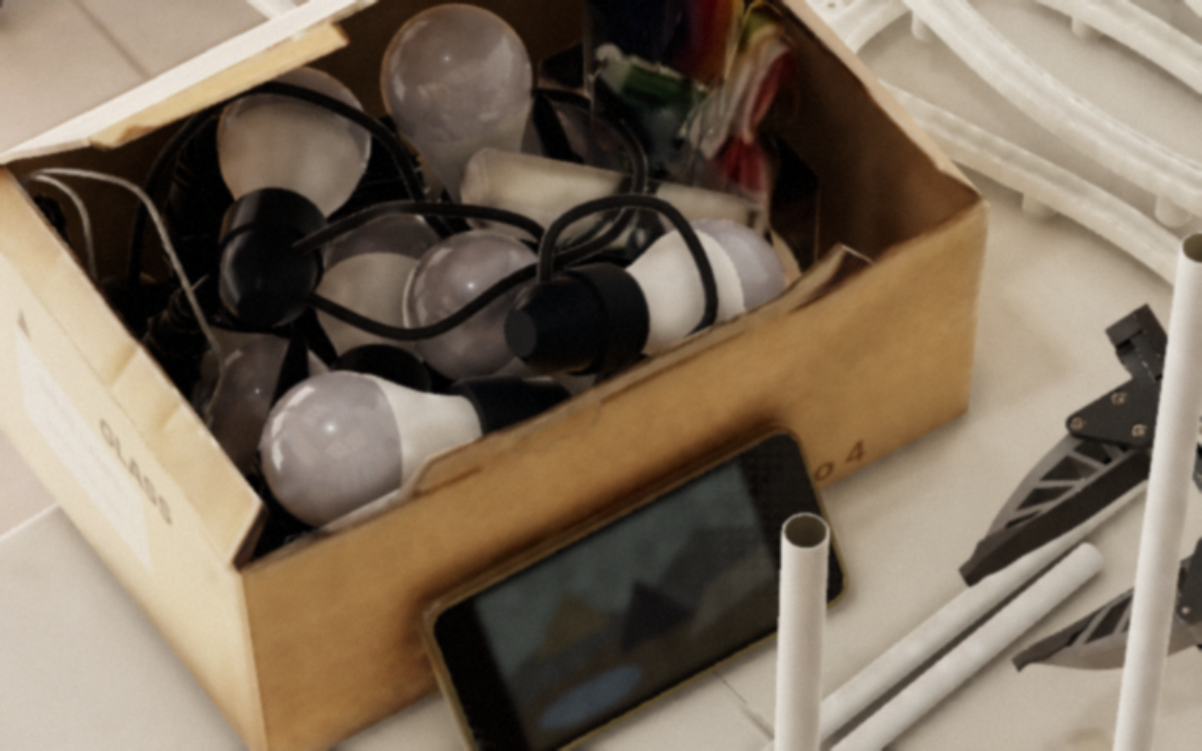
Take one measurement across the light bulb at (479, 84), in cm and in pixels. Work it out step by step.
Physical size ~ 5.8 cm
Endpoints: (399, 131), (528, 56)
Apparent size = sqrt((528 - 399)**2 + (131 - 56)**2) = 149 px
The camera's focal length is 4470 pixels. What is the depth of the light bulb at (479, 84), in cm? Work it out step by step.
Distance = focal length * physical size / apparent size = 4470 * 5.8 / 149 = 174.0 cm
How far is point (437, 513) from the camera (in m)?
1.66
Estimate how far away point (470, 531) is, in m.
1.67
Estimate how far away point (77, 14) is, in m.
2.98
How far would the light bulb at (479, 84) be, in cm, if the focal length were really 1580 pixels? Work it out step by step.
Distance = focal length * physical size / apparent size = 1580 * 5.8 / 149 = 61.5 cm
